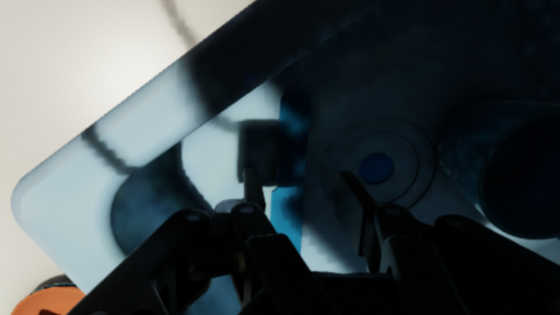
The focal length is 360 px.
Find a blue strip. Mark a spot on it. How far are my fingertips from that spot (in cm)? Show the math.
Where the fingertips would meet: at (295, 187), depth ≈ 17.2 cm
Blue strip: at (289, 117), depth ≈ 17.8 cm
Ahead = object depth − fingertip depth = 17.8 − 17.2 = 0.6 cm
Right of the fingertips ≈ -0.2 cm
Down from the fingertips ≈ -3.4 cm
Straight-line distance = √(ahead² + right² + down²) = √(0.6² + (-0.2)² + (-3.4)²) = 3.5 cm
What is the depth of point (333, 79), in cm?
17.5
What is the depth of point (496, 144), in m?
0.139
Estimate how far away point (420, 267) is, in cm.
9.0
